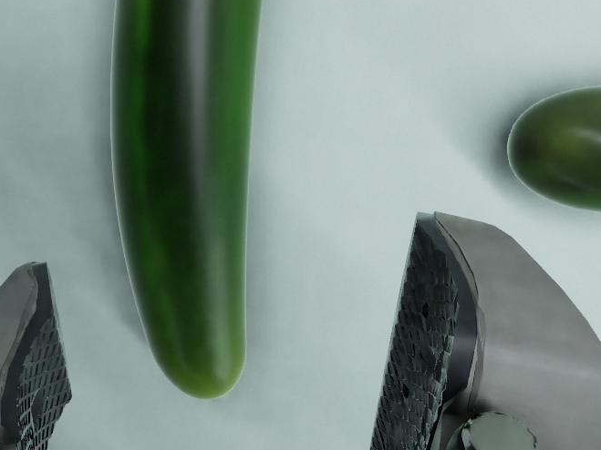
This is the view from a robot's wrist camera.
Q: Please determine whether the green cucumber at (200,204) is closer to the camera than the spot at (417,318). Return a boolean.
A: False
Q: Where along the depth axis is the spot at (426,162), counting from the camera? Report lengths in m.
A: Close to 0.204 m.
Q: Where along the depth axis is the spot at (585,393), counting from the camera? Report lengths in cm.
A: Its depth is about 8.5 cm.
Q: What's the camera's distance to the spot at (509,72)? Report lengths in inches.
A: Around 7.7 in.
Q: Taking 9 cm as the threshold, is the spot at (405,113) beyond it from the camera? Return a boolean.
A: True
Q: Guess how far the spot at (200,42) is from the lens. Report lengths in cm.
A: I'd say 16.0 cm.
